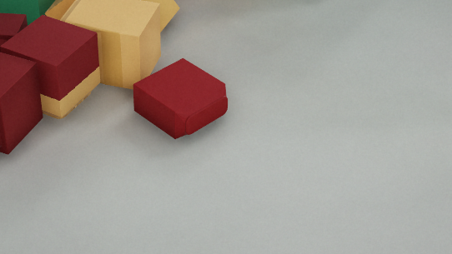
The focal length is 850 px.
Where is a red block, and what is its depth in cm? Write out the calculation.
Location: (188, 92)
Endpoints: (144, 118), (218, 79)
Size in the image = sqrt((218 - 144)**2 + (118 - 79)**2) = 84 px
Actual size ~ 3.8 cm
Distance from the camera = focal length * actual size / size in the image = 850 * 3.8 / 84 = 38.5 cm
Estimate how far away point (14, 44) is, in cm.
38.4
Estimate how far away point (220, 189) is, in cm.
35.6
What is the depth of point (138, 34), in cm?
39.5
